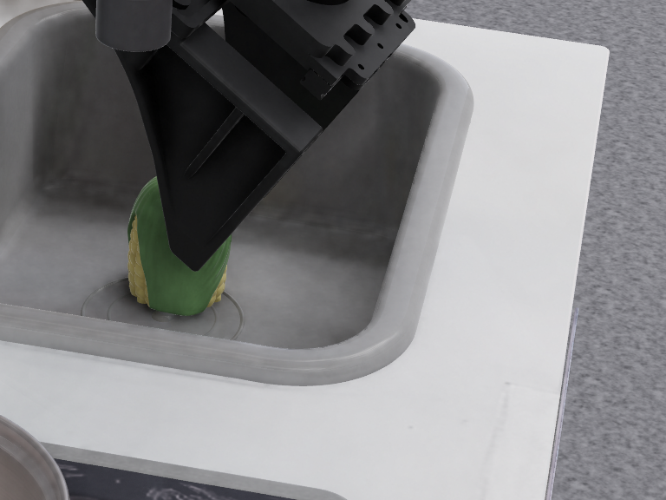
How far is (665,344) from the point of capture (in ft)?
6.161

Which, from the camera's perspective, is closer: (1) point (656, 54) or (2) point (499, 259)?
(2) point (499, 259)

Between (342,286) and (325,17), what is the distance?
139 millimetres

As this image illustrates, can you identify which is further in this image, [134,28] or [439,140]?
[439,140]

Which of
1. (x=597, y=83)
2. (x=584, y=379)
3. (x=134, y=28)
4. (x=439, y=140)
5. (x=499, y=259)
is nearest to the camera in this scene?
(x=134, y=28)

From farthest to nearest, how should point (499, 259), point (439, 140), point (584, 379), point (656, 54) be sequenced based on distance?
point (656, 54)
point (584, 379)
point (439, 140)
point (499, 259)

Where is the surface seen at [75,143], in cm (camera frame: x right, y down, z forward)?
(-10.2, -4.2, 82.6)

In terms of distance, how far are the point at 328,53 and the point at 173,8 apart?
0.052m

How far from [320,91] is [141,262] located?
11.6 cm

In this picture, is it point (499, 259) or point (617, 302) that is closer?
point (499, 259)

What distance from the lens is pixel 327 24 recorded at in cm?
66.8

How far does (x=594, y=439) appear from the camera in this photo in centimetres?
173.5

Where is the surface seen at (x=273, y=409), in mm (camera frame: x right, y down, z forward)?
(-17, 45, 588)

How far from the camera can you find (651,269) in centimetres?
199.6

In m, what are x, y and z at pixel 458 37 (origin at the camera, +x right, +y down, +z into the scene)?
(0.050, -0.084, 0.828)

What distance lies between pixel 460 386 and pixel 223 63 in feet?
0.439

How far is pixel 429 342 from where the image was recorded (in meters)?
0.626

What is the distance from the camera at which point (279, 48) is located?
74.1 cm

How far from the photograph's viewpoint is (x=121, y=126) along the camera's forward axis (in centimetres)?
82.2

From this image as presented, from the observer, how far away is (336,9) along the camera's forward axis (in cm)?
67.8

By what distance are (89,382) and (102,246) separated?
0.659 ft

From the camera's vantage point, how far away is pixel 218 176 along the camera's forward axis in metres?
0.692

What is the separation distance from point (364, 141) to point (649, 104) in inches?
61.34
